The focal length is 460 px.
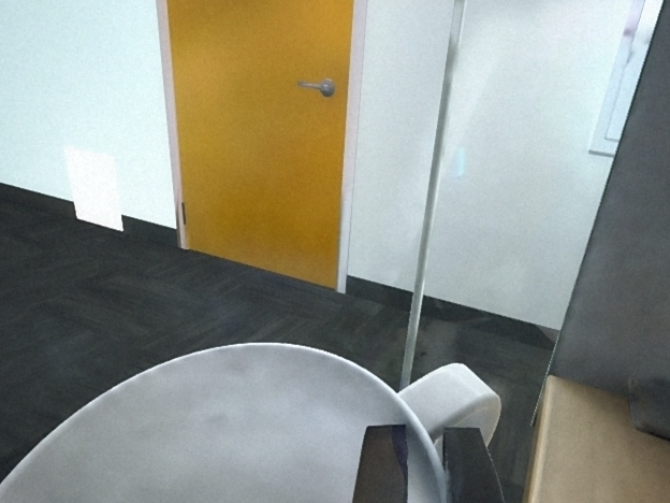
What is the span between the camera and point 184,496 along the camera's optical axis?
109 millimetres

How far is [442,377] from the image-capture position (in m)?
0.089

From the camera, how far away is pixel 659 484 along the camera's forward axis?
0.606 feet

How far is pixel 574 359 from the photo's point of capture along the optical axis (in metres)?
0.265

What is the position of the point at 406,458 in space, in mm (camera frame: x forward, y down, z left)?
(65, 31, -11)

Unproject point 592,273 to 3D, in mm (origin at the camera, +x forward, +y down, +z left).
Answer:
(253, 14, -154)

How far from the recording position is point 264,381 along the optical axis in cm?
9.9

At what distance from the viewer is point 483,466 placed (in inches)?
2.41

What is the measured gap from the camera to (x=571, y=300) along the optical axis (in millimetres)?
261

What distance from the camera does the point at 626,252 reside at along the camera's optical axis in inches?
9.55

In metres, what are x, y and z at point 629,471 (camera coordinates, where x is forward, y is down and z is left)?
(0.192, 0.107, -0.144)

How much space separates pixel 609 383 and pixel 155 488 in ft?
0.869

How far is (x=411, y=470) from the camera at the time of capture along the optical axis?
0.271 feet
